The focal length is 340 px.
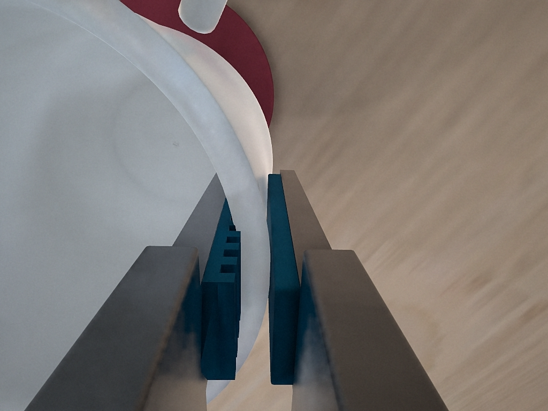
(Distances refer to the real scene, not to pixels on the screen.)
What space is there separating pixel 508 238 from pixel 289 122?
0.465ft

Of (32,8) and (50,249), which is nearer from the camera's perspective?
(32,8)

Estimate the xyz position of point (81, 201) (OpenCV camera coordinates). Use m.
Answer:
(-0.077, -0.002, 0.138)

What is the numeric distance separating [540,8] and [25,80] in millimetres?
206

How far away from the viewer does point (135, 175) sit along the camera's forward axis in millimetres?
153

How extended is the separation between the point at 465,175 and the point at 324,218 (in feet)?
0.26

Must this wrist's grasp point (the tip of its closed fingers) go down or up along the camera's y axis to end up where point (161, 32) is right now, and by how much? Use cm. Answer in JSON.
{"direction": "up", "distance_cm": 3.0}

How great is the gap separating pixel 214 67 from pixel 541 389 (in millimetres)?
303

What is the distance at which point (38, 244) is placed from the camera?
0.369 ft

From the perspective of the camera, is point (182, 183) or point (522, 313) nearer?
point (182, 183)

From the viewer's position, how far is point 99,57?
0.12 m

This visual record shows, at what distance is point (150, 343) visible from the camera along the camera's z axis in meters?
0.03

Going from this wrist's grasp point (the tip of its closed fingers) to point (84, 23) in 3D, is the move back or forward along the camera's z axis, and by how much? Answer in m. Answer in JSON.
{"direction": "back", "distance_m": 0.043}

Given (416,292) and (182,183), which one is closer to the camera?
(182,183)

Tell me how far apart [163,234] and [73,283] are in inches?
1.69

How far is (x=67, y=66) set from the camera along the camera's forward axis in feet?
0.38

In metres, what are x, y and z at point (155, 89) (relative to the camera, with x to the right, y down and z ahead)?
(-0.048, -0.047, 0.139)

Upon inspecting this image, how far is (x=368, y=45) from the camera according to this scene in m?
0.16

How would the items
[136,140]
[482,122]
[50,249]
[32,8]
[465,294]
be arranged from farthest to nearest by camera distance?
1. [465,294]
2. [482,122]
3. [136,140]
4. [50,249]
5. [32,8]

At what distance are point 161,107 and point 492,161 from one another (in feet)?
0.55

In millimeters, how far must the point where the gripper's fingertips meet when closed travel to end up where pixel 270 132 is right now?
98

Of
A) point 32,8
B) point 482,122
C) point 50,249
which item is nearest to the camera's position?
point 32,8

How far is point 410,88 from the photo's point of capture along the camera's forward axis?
0.17 m

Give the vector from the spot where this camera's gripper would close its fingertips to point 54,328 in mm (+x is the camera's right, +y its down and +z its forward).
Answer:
(-57, 35, 8)

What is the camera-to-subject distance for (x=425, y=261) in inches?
8.06

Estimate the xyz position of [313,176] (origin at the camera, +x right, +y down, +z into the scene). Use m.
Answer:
(0.022, -0.016, 0.187)

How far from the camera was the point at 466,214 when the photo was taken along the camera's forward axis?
19.3 cm
